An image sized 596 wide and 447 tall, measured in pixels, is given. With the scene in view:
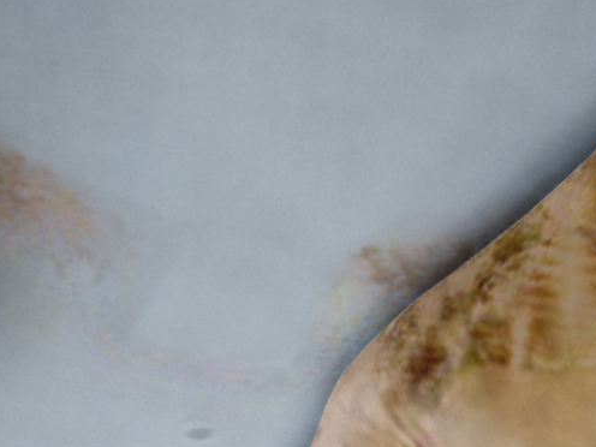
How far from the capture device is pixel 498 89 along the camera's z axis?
181mm

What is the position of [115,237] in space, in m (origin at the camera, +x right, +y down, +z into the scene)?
(-0.033, 0.003, 0.197)

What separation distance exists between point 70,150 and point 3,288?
36 mm

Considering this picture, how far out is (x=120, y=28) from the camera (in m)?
0.169

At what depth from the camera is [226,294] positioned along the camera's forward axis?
20.8 cm

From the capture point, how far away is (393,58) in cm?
17.6

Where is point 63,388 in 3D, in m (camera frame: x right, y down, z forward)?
(-0.048, 0.034, 0.222)

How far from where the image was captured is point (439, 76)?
0.178m

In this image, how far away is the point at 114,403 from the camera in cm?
22.6

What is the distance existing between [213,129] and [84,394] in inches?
2.85

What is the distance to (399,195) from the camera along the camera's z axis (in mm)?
194

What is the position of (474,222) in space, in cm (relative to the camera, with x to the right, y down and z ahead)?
(3.2, 0.0, 19.9)

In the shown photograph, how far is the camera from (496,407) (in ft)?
0.585

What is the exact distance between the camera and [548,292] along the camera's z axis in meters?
0.174

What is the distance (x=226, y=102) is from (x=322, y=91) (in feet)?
0.052
